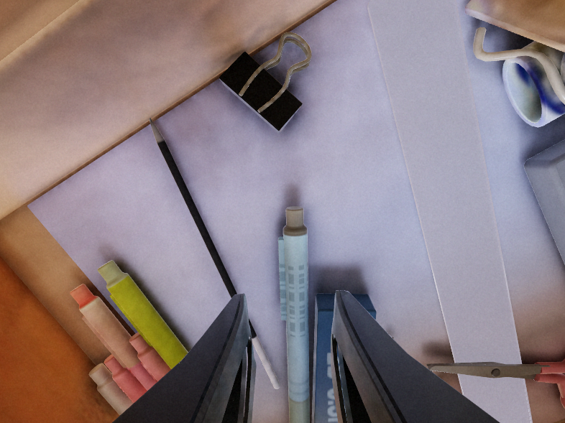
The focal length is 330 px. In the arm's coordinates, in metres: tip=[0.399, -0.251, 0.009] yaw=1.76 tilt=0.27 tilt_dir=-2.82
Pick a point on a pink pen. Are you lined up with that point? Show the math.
Pink pen: pixel (98, 317)
Where the gripper would land: (289, 269)
Gap right in the image ≈ -0.083 m
Gap up in the image ≈ -0.022 m
Image right, in the arm's axes = (cos(yaw), sin(yaw)) = (cos(1.76), sin(1.76)) = (-0.188, 0.982)
Image up, in the arm's axes = (-sin(yaw), cos(yaw)) = (-0.982, -0.188)
Move = gap right × image right + gap up × image up = -0.083 × (-0.188, 0.982) + (-0.022) × (-0.982, -0.188) = (0.037, -0.077) m
Target = tip + move = (0.399, -0.251) + (0.037, -0.077) = (0.436, -0.328) m
Distance to move = √(0.037² + (-0.077)²) = 0.085 m
Lined up (within 0.02 m)? 0.085 ≥ 0.02, so no
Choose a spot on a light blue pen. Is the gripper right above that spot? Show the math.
Light blue pen: pixel (298, 311)
Where the gripper would land: (289, 269)
Gap right in the image ≈ 0.003 m
Gap up in the image ≈ -0.019 m
Image right, in the arm's axes = (cos(yaw), sin(yaw)) = (cos(1.76), sin(1.76)) = (-0.188, 0.982)
Image up, in the arm's axes = (-sin(yaw), cos(yaw)) = (-0.982, -0.188)
Move = gap right × image right + gap up × image up = 0.003 × (-0.188, 0.982) + (-0.019) × (-0.982, -0.188) = (0.018, 0.007) m
Target = tip + move = (0.399, -0.251) + (0.018, 0.007) = (0.417, -0.244) m
Distance to move = √(0.018² + 0.007²) = 0.019 m
Lined up (within 0.02 m)? 0.019 < 0.02, so yes
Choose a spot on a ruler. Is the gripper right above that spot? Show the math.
Ruler: pixel (430, 70)
Where the gripper would land: (289, 269)
Gap right in the image ≈ 0.051 m
Gap up in the image ≈ 0.071 m
Image right, in the arm's axes = (cos(yaw), sin(yaw)) = (cos(1.76), sin(1.76)) = (-0.188, 0.982)
Image up, in the arm's axes = (-sin(yaw), cos(yaw)) = (-0.982, -0.188)
Move = gap right × image right + gap up × image up = 0.051 × (-0.188, 0.982) + 0.071 × (-0.982, -0.188) = (-0.079, 0.037) m
Target = tip + move = (0.399, -0.251) + (-0.079, 0.037) = (0.320, -0.214) m
Distance to move = √((-0.079)² + 0.037²) = 0.087 m
Lined up (within 0.02 m)? 0.087 ≥ 0.02, so no
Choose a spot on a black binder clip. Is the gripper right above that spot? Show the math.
Black binder clip: pixel (240, 79)
Where the gripper would land: (289, 269)
Gap right in the image ≈ -0.014 m
Gap up in the image ≈ 0.069 m
Image right, in the arm's axes = (cos(yaw), sin(yaw)) = (cos(1.76), sin(1.76)) = (-0.188, 0.982)
Image up, in the arm's axes = (-sin(yaw), cos(yaw)) = (-0.982, -0.188)
Move = gap right × image right + gap up × image up = -0.014 × (-0.188, 0.982) + 0.069 × (-0.982, -0.188) = (-0.065, -0.027) m
Target = tip + move = (0.399, -0.251) + (-0.065, -0.027) = (0.334, -0.278) m
Distance to move = √((-0.065)² + (-0.027)²) = 0.070 m
Lined up (within 0.02 m)? 0.070 ≥ 0.02, so no
